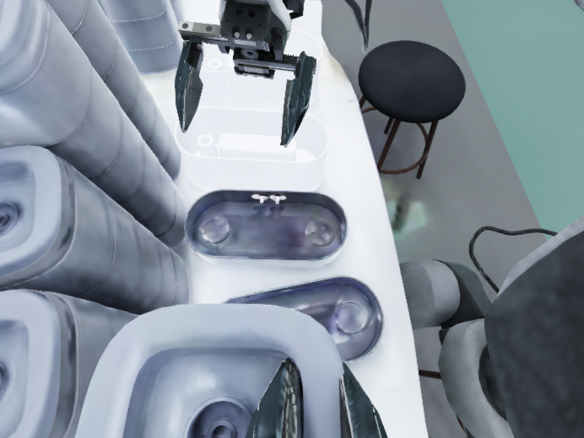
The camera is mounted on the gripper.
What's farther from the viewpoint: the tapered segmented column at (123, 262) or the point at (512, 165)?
point at (512, 165)

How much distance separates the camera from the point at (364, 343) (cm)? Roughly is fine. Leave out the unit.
34

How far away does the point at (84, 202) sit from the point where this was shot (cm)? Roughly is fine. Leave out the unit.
20

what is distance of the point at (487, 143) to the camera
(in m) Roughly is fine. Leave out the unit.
1.37

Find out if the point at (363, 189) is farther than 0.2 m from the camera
Yes

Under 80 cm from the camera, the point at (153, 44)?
Yes

